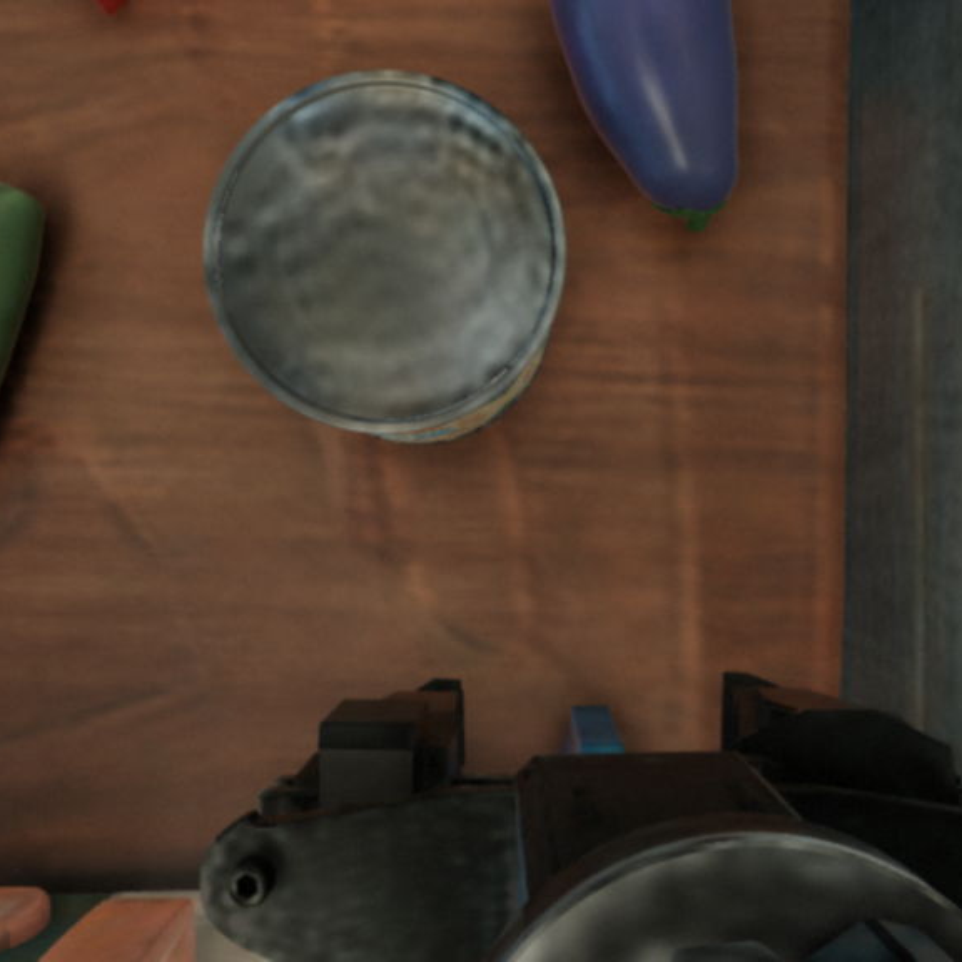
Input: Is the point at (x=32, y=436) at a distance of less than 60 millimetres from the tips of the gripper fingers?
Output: No.
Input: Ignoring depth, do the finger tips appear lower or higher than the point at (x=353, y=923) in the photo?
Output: Higher.
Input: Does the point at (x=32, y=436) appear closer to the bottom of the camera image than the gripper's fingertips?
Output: No.
